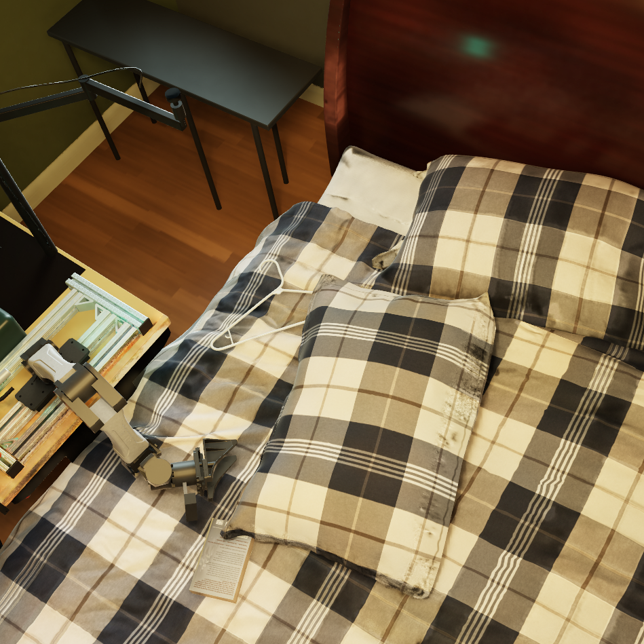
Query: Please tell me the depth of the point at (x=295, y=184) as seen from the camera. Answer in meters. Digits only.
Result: 3.30
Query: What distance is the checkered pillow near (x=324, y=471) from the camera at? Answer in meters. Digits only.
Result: 1.83
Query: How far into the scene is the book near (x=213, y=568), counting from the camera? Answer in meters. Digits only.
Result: 1.86
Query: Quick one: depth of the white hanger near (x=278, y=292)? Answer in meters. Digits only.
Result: 2.25
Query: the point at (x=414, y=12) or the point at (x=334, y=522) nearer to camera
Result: point at (x=334, y=522)
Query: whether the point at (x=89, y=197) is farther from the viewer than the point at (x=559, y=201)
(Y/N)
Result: Y
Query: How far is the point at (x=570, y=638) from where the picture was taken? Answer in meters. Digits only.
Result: 1.71
